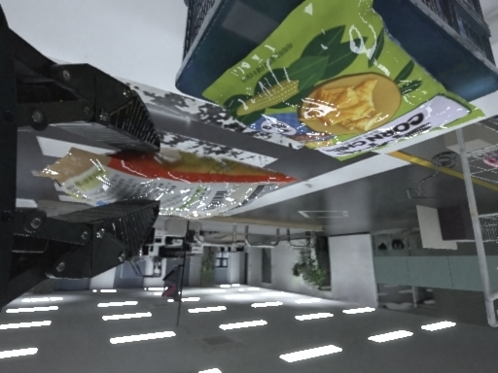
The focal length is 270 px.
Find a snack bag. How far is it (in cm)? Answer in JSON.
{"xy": [157, 173], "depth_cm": 16.6}
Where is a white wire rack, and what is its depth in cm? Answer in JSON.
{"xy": [489, 302], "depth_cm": 100.4}
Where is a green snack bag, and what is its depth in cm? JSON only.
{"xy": [361, 69], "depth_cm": 19.4}
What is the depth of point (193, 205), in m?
0.210
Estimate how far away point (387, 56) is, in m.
0.193
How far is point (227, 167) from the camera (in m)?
0.217
